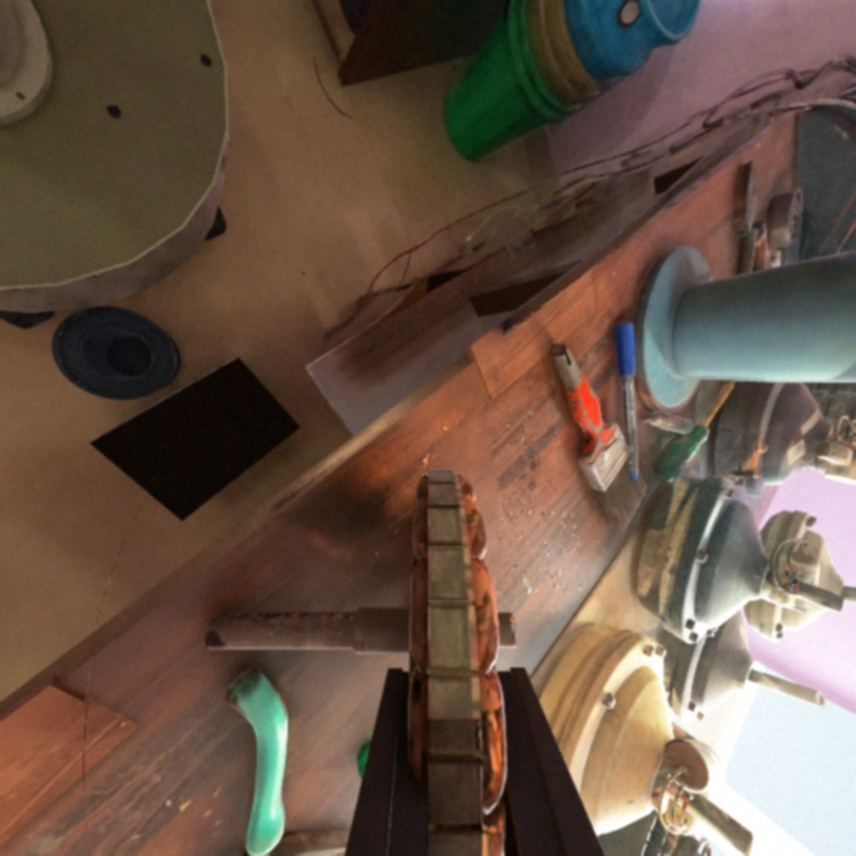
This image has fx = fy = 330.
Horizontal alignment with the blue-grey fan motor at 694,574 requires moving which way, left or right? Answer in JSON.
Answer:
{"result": "right"}
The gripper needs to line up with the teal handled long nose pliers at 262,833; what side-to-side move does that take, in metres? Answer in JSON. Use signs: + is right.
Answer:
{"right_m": -0.086}
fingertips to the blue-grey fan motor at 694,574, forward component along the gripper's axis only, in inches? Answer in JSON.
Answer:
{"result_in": 7.7}
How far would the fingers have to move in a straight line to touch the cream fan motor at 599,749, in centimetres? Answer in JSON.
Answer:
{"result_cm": 25.9}
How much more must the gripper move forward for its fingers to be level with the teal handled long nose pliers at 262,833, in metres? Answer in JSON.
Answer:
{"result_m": 0.035}
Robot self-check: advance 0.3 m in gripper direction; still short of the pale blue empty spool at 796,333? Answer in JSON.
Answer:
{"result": false}
